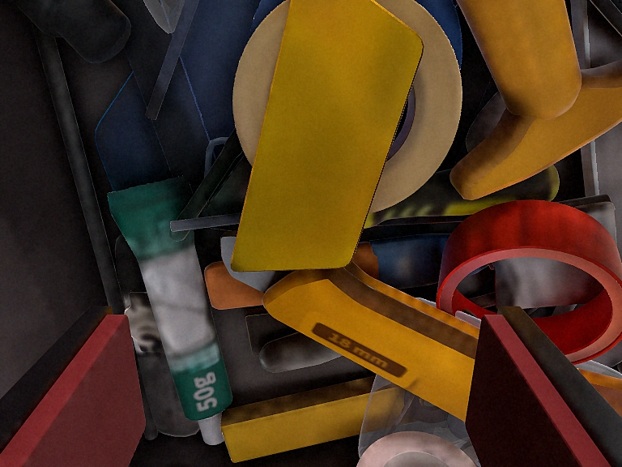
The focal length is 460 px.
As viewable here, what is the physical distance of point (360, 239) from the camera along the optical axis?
218 millimetres

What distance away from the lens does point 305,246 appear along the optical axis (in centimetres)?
16.3

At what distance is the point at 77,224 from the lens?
20.8cm

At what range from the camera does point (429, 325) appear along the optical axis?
0.582 feet

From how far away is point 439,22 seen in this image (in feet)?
0.490

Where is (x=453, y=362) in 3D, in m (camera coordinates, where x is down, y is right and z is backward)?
(0.050, 0.055, -0.180)

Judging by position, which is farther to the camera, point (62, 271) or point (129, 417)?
point (62, 271)

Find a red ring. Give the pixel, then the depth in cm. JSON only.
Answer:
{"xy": [531, 229], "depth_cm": 16.4}

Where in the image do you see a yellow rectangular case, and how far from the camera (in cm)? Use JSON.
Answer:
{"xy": [238, 429], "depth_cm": 23.0}

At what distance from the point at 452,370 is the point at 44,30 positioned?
0.652ft

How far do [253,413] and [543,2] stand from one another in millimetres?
208

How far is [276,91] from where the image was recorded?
0.471 ft

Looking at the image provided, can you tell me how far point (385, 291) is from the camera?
7.27 inches

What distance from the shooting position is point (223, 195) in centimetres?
18.9

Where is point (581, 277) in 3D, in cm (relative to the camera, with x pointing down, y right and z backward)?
(1.8, 11.3, -19.3)

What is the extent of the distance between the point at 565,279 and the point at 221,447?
193mm

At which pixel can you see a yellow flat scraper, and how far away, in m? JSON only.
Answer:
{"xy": [341, 126], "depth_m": 0.147}

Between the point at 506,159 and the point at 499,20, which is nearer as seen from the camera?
the point at 499,20

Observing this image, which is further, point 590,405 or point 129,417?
point 129,417

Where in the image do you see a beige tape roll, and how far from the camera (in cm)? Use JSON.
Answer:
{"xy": [439, 100], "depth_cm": 14.6}

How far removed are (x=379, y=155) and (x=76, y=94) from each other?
135 mm
